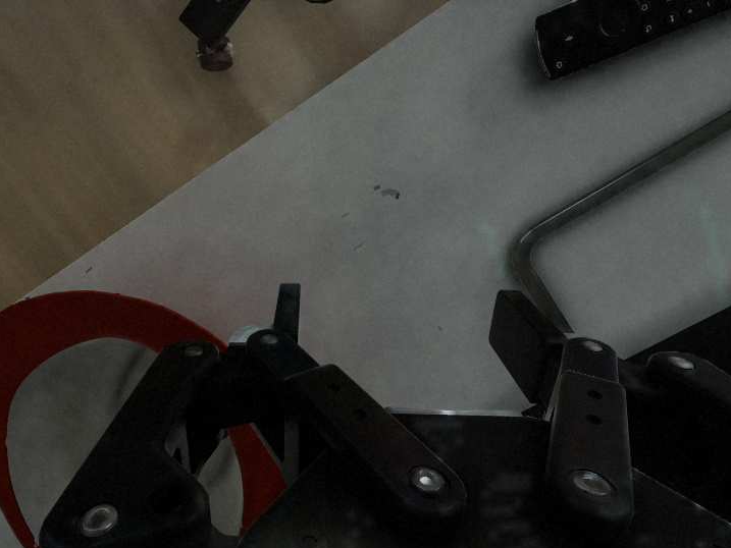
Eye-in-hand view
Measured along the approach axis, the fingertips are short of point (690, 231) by 6 inches.
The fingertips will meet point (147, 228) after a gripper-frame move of 6 inches to the left, 1 inch down and 7 inches forward.
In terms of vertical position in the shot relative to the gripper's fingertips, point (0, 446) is further down.
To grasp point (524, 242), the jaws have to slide right.
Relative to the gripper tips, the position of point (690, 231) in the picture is higher.
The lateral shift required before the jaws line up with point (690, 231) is 9 inches to the right.
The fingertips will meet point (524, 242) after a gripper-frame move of 5 inches to the right, 1 inch down and 6 inches forward.
